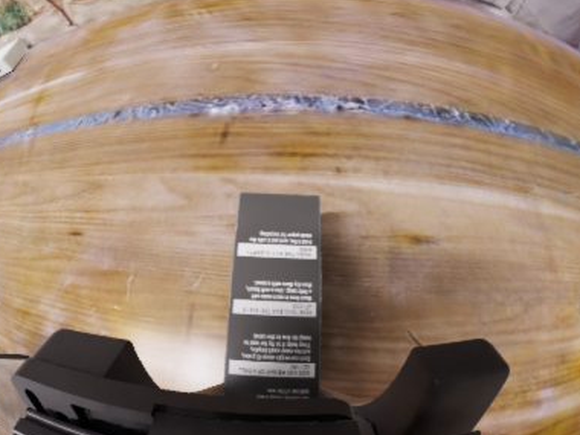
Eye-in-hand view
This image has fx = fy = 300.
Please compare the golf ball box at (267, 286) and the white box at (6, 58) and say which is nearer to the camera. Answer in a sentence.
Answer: The closer one is the golf ball box.
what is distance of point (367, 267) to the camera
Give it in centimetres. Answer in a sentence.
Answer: I'd estimate 19.9cm.
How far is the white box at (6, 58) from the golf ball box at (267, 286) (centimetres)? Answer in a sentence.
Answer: It comes to 72.4cm.
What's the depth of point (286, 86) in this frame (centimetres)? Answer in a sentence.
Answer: Point (286, 86) sits about 26.4cm away.
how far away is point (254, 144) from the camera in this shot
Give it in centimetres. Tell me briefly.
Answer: 24.2cm from the camera.
